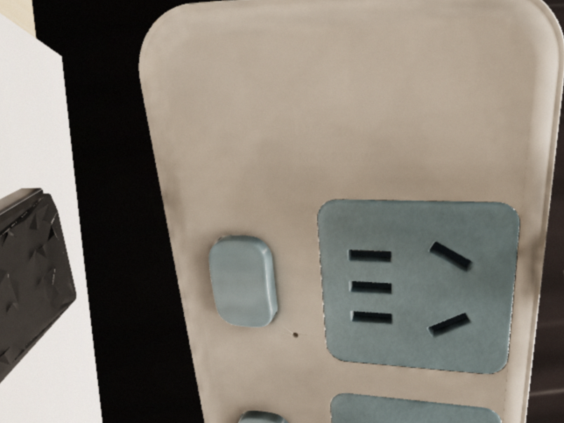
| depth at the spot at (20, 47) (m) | 0.406 |
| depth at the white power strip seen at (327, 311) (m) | 0.098 |
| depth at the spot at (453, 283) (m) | 0.088 |
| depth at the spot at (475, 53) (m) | 0.075 |
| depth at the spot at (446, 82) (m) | 0.078 |
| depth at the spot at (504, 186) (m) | 0.080 |
